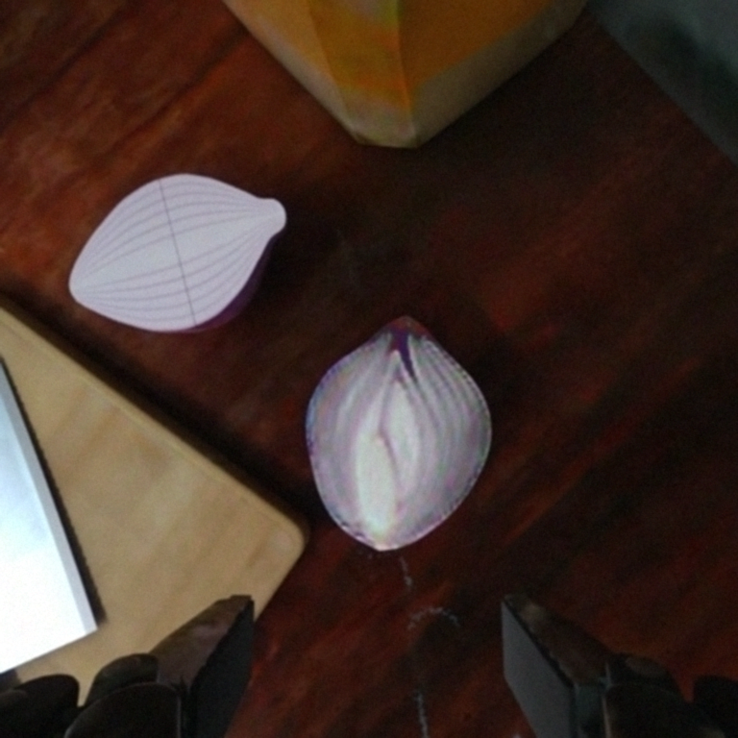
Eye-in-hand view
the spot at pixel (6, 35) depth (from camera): 240 mm
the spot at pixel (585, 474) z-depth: 212 mm
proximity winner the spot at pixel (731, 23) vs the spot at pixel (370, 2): the spot at pixel (370, 2)
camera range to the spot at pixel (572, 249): 219 mm
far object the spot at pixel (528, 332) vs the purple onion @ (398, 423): the spot at pixel (528, 332)
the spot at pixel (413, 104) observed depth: 196 mm
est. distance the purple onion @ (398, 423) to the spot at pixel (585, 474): 111 mm
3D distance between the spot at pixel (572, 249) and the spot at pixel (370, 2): 148 mm
